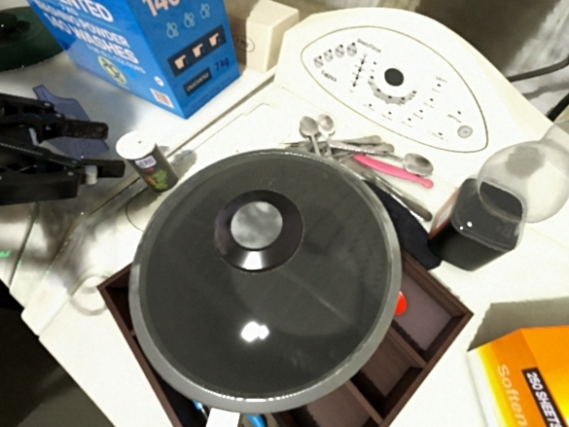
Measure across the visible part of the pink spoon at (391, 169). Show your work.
Actual size ≈ 14.2 cm
Edges: (352, 156), (433, 184)
Size in pixels = sqrt((433 - 352)^2 + (184 - 156)^2) = 86 px
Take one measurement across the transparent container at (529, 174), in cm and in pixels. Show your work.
Actual size ≈ 7.7 cm
Edges: (504, 147), (561, 209)
Size in pixels = sqrt((561 - 504)^2 + (209 - 147)^2) = 84 px
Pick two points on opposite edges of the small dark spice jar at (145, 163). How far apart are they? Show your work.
Actual size ≈ 4.4 cm
Edges: (136, 172), (161, 150)
Size in pixels = sqrt((161 - 136)^2 + (172 - 150)^2) = 33 px
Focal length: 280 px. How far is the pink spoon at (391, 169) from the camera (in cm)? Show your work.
Depth = focal length * actual size / size in pixels = 280 * 14.2 / 86 = 46.2 cm
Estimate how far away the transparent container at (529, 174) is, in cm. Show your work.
Depth = focal length * actual size / size in pixels = 280 * 7.7 / 84 = 25.7 cm
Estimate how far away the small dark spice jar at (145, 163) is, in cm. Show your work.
Depth = focal length * actual size / size in pixels = 280 * 4.4 / 33 = 37.3 cm
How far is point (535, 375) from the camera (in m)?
0.234
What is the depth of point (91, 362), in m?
0.360
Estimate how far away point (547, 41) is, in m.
0.578
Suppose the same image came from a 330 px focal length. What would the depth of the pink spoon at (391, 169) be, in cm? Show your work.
Depth = focal length * actual size / size in pixels = 330 * 14.2 / 86 = 54.5 cm
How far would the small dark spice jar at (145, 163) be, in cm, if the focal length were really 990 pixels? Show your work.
Depth = focal length * actual size / size in pixels = 990 * 4.4 / 33 = 132.0 cm
